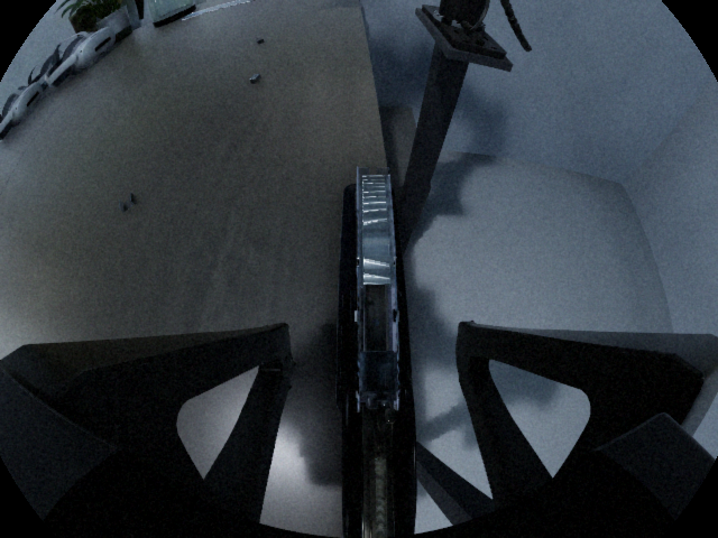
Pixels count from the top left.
### Give me the range from the camera to the point at (49, 288).
1: 0.128 m
2: 0.216 m
1: 0.128 m

### Give me the range from the camera to the point at (136, 224).
1: 0.086 m
2: 0.151 m
2: 0.151 m

### Give me the range from the camera to the point at (579, 242).
1: 1.042 m
2: 1.663 m
3: 2.654 m
1: 1.042 m

### Give me the range from the camera to the point at (185, 80).
1: 0.143 m
2: 0.233 m
2: 0.233 m

### Give me the range from the camera to the point at (337, 442).
1: 0.109 m
2: 0.055 m
3: 0.432 m
4: 0.217 m
1: 0.109 m

### Give me the range from the camera to the point at (58, 238).
1: 0.424 m
2: 0.147 m
3: 0.722 m
4: 0.250 m
2: 0.147 m

### Is distance camera to the point at (322, 197) smaller than 0.09 m?
1: No
2: Yes
1: No

### Estimate how far the point at (58, 238) lies from the point at (337, 442) in the physical scene.
1: 0.700 m
2: 0.287 m
3: 0.184 m
4: 0.449 m
2: 0.287 m

